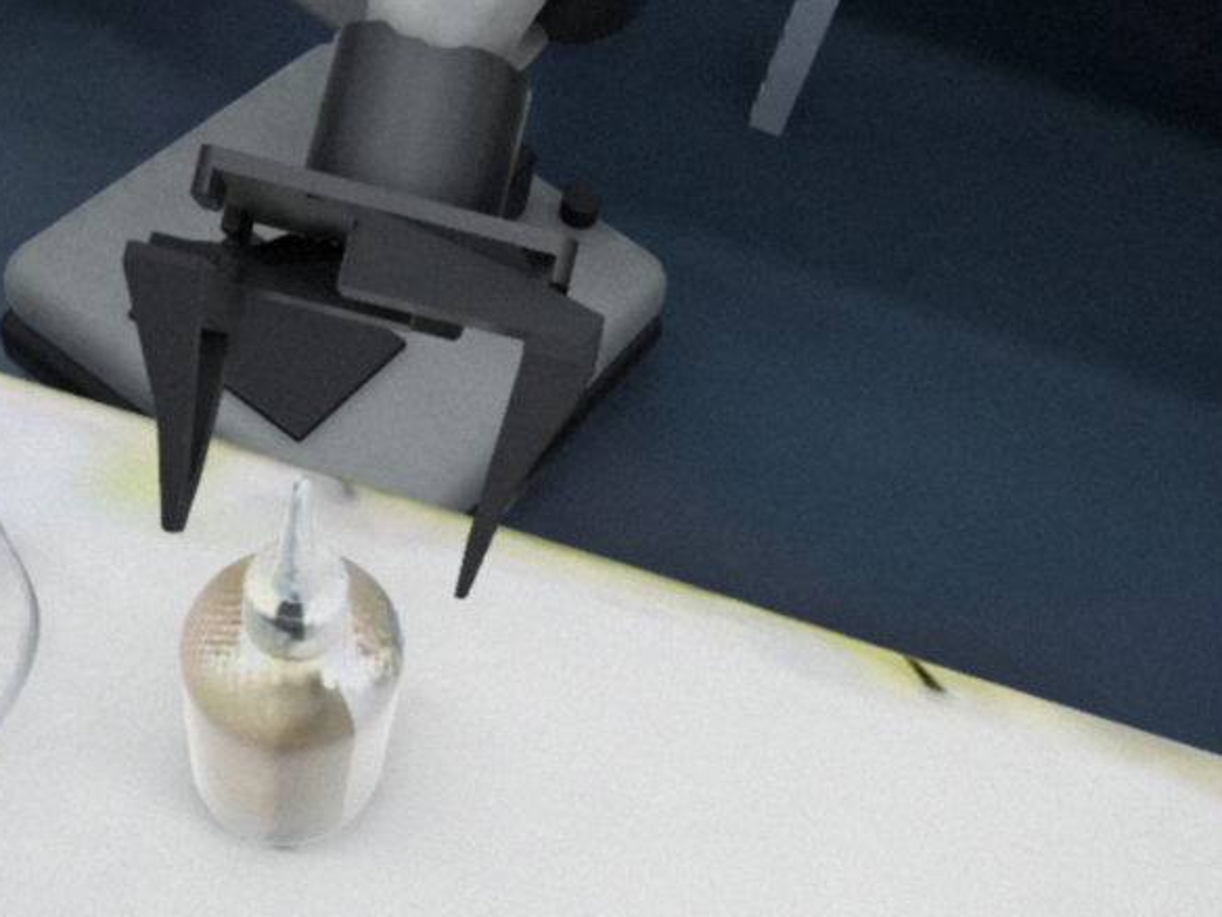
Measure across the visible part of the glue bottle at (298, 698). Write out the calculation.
Actual size ≈ 5.6 cm
Endpoints: (184, 698), (397, 698)
Size in the image = 397 − 184 = 213 px
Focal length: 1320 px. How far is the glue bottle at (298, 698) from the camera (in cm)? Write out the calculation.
Depth = focal length × actual size / size in the image = 1320 × 5.6 / 213 = 34.7 cm
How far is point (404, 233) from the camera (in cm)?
34.6
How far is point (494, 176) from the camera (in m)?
0.367
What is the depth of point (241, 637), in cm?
34.2
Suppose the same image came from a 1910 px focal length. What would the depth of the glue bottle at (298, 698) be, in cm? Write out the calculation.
Depth = focal length × actual size / size in the image = 1910 × 5.6 / 213 = 50.2 cm
